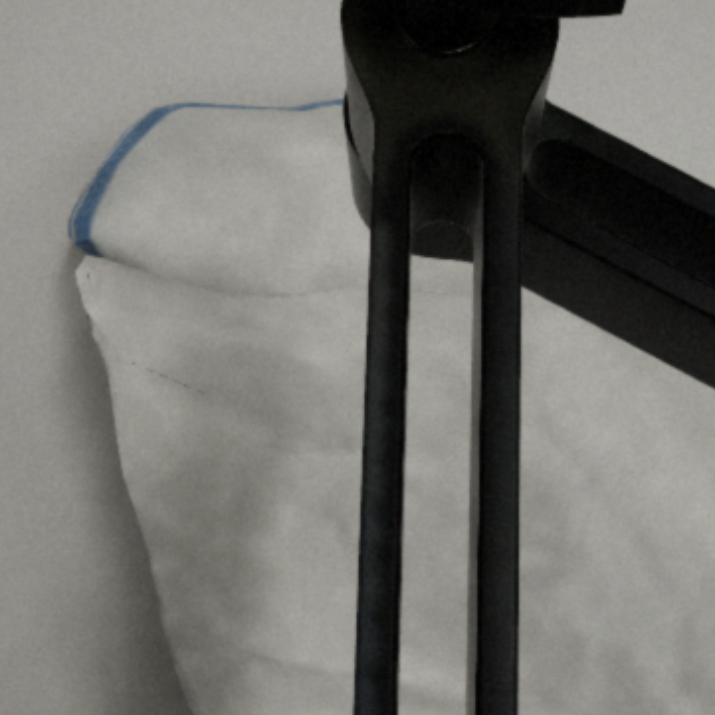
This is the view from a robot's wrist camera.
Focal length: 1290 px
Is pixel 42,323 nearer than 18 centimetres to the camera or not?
No.
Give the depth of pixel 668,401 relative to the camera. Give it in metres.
0.31
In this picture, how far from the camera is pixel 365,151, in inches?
7
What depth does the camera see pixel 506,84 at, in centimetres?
15
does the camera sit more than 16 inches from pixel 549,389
No.
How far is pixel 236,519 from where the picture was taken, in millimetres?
330
